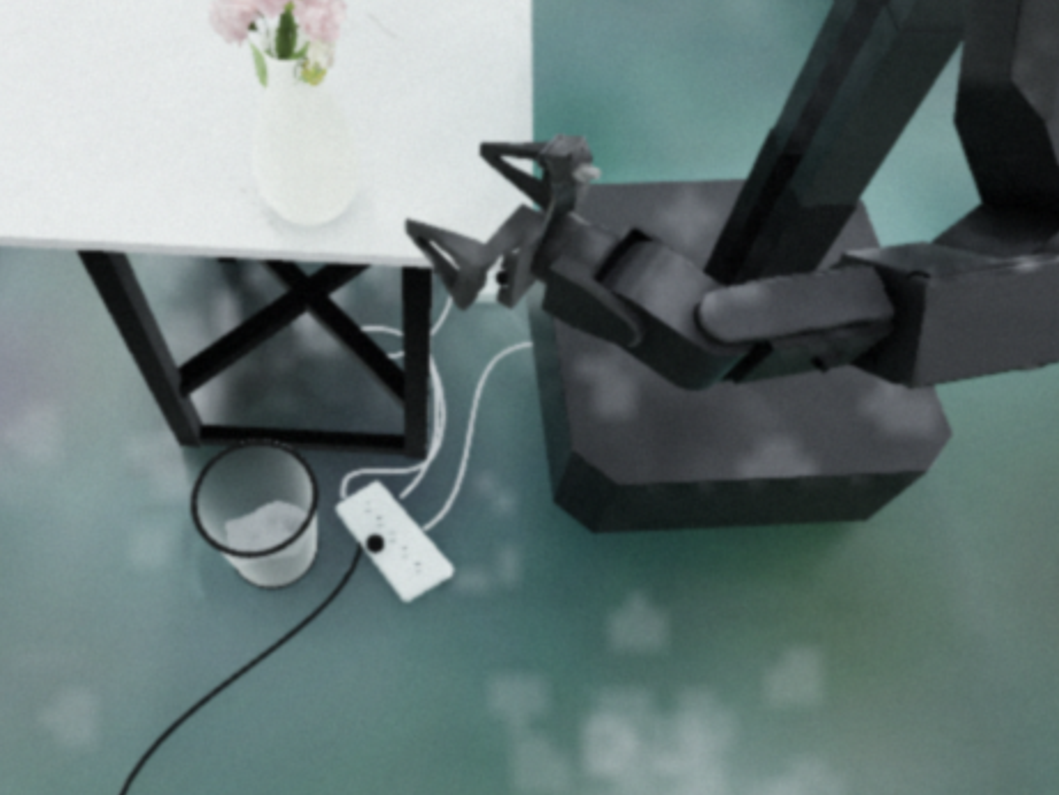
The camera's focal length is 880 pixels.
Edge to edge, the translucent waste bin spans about 0.19 metres.
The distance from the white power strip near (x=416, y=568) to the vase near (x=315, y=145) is 0.84 metres.
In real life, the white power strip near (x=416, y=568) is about 0.22 metres long.
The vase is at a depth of 0.85 metres.
